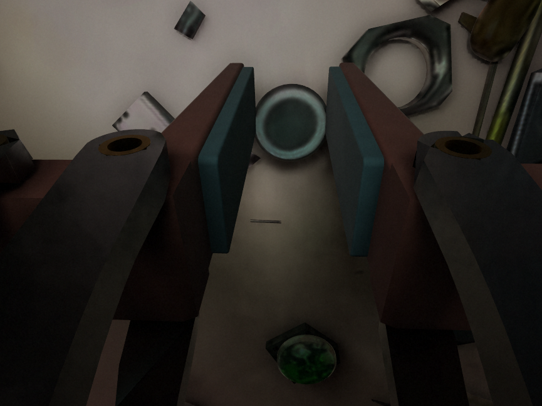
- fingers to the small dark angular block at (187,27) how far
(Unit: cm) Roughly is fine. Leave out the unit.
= 5
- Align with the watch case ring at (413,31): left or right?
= right
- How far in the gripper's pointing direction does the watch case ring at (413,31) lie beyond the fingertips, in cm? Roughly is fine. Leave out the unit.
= 2
